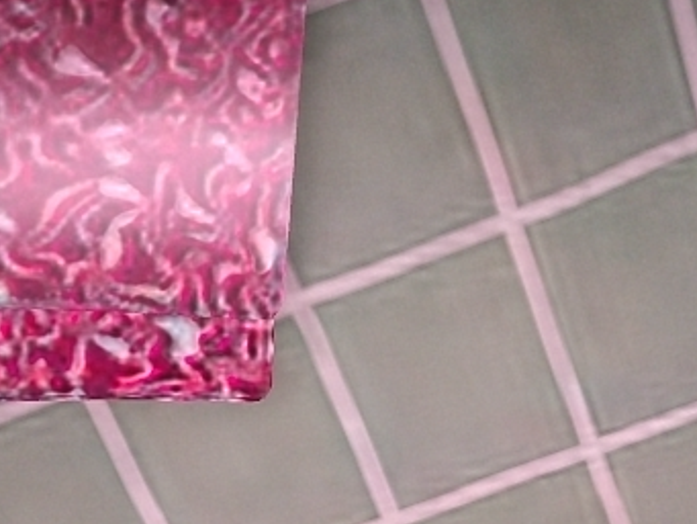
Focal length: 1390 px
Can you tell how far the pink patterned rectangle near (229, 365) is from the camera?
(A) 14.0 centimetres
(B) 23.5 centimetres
(B) 23.5 centimetres
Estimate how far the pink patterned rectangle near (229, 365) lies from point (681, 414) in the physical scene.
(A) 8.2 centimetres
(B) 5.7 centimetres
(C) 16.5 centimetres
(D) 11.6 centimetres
(A) 8.2 centimetres
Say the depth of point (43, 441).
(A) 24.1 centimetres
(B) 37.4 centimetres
(A) 24.1 centimetres
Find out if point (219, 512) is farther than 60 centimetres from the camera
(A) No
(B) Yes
(A) No
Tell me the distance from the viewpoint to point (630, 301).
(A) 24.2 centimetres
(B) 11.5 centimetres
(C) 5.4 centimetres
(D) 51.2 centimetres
(A) 24.2 centimetres
